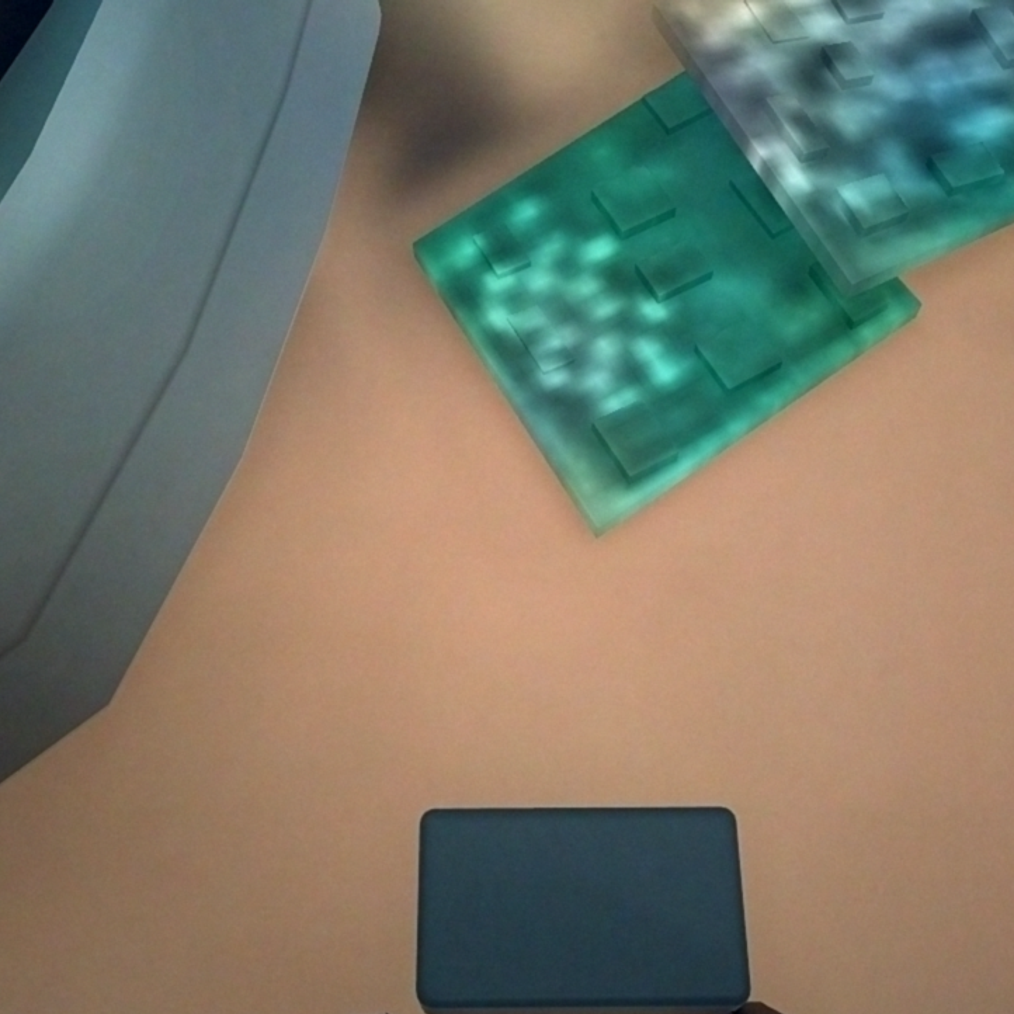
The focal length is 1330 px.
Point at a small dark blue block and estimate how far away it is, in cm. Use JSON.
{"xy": [549, 948], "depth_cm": 8.0}
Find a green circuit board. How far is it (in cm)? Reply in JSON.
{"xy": [657, 225], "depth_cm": 14.2}
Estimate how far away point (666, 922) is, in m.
0.08
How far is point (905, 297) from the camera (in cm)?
13.8
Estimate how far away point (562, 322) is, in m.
0.14
